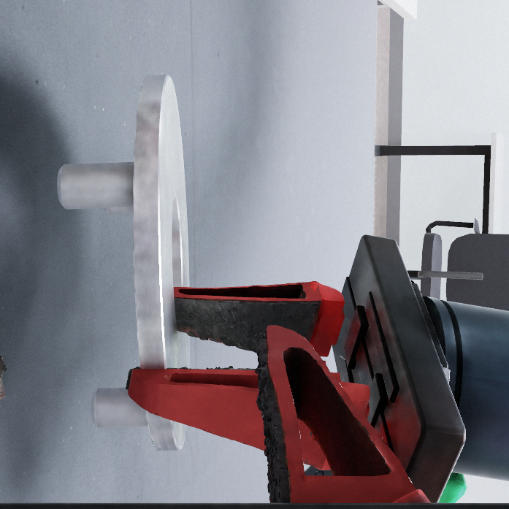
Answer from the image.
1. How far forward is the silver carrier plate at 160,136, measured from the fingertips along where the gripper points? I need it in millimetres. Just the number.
133
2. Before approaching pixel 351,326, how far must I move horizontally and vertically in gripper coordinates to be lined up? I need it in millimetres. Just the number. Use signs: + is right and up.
[64, -68]
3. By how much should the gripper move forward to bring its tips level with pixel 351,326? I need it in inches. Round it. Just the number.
6
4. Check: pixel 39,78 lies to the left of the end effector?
yes
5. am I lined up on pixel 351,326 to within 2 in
no
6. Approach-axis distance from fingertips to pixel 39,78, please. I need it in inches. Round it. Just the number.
9
